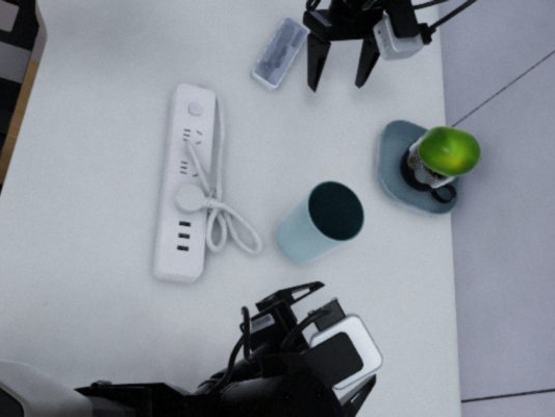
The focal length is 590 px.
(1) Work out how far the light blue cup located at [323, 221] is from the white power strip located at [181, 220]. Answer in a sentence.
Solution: The Euclidean distance from the light blue cup located at [323, 221] to the white power strip located at [181, 220] measures 177 millimeters.
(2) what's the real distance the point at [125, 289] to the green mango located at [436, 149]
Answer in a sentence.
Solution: The point at [125, 289] and the green mango located at [436, 149] sit about 418 millimeters from each other.
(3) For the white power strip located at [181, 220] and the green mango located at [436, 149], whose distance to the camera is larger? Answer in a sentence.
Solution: Comparing how far the white power strip located at [181, 220] and the green mango located at [436, 149] are from the camera, the farther is the green mango.
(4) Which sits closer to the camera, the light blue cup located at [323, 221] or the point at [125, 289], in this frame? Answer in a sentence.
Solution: From the camera's viewpoint, the closer of the light blue cup located at [323, 221] and the point at [125, 289] is the point at [125, 289].
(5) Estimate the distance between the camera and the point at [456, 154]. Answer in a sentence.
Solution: In camera coordinates, the point at [456, 154] has a depth of 744 millimeters.
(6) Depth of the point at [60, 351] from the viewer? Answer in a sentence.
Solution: The distance from the camera to the point at [60, 351] is 578 millimeters.
